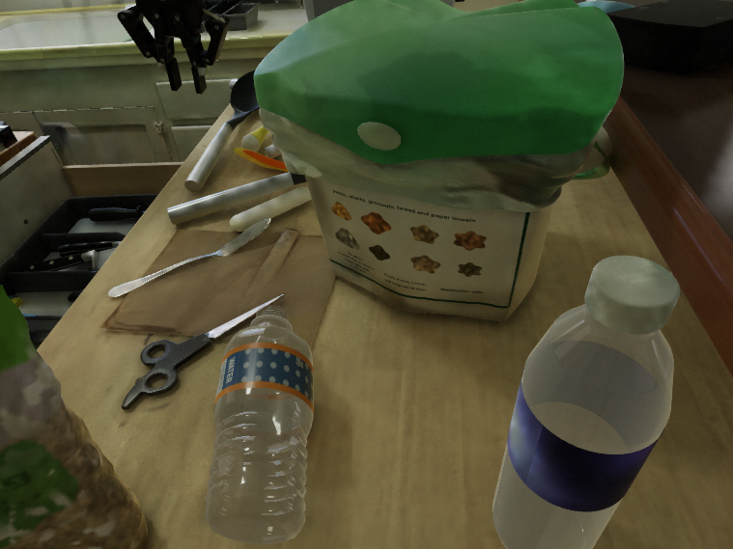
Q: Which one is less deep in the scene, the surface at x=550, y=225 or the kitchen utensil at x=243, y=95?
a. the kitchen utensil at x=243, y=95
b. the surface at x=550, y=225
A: b.
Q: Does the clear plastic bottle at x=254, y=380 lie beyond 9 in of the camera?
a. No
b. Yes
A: b.
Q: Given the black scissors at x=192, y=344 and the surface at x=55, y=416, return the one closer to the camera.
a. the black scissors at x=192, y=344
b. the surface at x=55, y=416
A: b.
